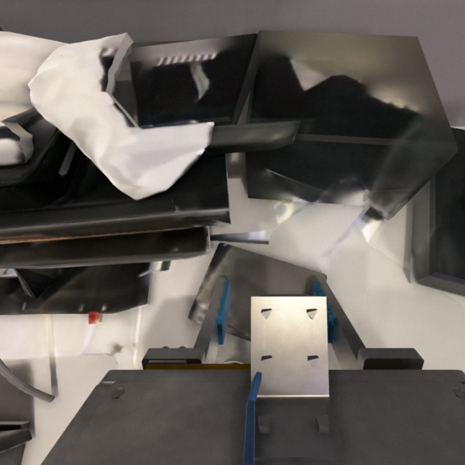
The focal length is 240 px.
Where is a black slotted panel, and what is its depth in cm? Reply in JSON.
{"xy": [221, 81], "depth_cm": 17.3}
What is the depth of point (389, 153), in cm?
17.8
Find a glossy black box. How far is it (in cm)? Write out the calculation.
Location: (350, 94)
Edges: (246, 121), (452, 130)
Size in the image = √((452 - 246)² + (130 - 121)²) = 206 px
Actual size ≈ 15.0 cm
Distance from the camera = focal length × actual size / size in the image = 240 × 15.0 / 206 = 17.5 cm
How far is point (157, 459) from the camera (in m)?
0.067
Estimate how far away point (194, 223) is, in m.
0.155
